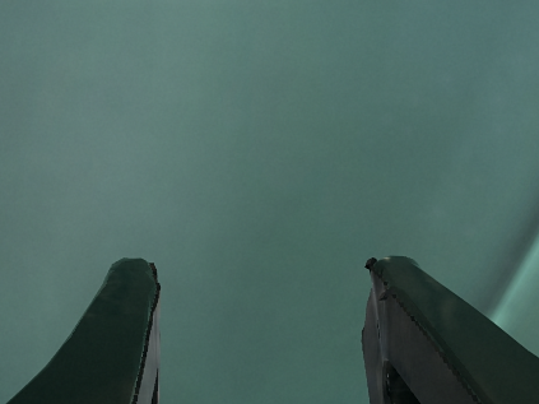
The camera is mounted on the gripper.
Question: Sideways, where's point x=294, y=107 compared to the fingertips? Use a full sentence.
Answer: For the fingers to line up with point x=294, y=107, the hand should shift 1.1 cm right.

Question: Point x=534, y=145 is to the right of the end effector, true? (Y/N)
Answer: Y

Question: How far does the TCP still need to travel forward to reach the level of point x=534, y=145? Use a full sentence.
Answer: The approach-axis offset between the TCP and point x=534, y=145 is 6.4 cm.

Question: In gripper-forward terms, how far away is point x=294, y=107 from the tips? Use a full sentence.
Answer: Moving straight along its axis, the tool tip reaches the level of point x=294, y=107 after 6.5 cm.

